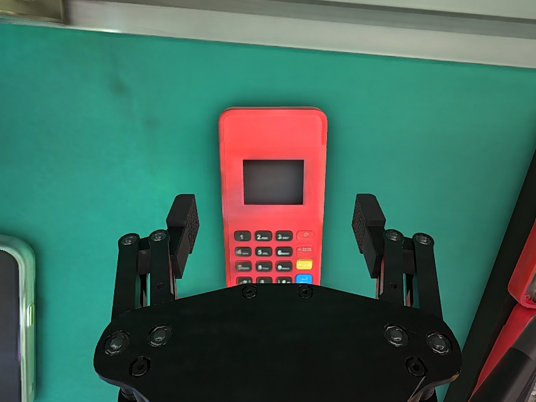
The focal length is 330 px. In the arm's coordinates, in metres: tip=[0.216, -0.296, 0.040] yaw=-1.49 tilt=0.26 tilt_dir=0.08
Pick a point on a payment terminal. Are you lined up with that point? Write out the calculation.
Payment terminal: pixel (275, 169)
Where the gripper would land: (275, 176)
Error right in the image: about -0.001 m
Error up in the image: about 0.004 m
Image right, in the arm's axes = (cos(yaw), sin(yaw)) = (cos(-1.49), sin(-1.49)) = (0.081, -0.997)
Image up, in the arm's axes = (-sin(yaw), cos(yaw)) = (0.997, 0.081)
Move = error right * image right + error up * image up = -0.001 * (0.081, -0.997) + 0.004 * (0.997, 0.081) = (0.004, 0.001) m
Target = tip + move = (0.216, -0.296) + (0.004, 0.001) = (0.220, -0.295) m
Distance to move = sqrt(0.004^2 + 0.001^2) = 0.004 m
Lined up (within 0.02 m)? 0.004 < 0.02, so yes
